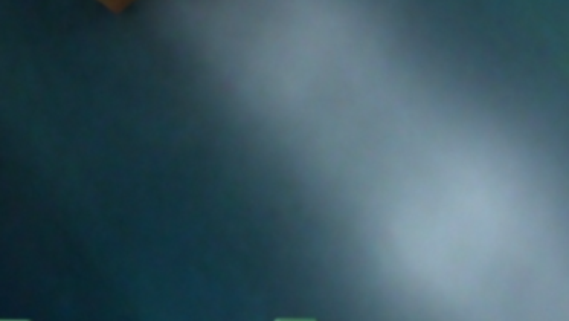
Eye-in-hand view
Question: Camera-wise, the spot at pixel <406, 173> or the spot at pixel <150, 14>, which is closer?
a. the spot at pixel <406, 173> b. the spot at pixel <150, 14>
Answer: a. the spot at pixel <406, 173>

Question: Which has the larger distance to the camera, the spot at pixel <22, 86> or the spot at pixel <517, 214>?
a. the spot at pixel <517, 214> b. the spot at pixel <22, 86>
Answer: b. the spot at pixel <22, 86>

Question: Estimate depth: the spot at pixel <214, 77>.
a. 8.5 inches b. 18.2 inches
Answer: b. 18.2 inches

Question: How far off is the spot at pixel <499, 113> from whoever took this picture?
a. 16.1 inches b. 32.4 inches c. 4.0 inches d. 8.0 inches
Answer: a. 16.1 inches

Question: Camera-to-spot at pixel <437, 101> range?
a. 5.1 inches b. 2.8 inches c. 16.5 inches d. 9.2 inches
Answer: c. 16.5 inches

